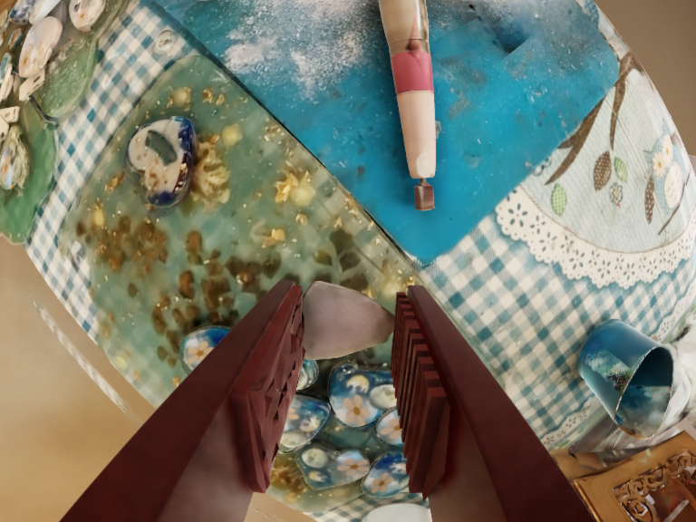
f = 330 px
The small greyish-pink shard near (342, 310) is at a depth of 76 mm.
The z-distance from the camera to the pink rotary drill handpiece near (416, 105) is 138 mm.
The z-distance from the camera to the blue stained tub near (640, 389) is 156 mm.
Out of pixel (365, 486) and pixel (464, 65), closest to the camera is pixel (464, 65).
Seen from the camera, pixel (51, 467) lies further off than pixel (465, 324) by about 29 mm.
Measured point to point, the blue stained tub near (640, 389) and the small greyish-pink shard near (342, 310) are 238 mm apart.
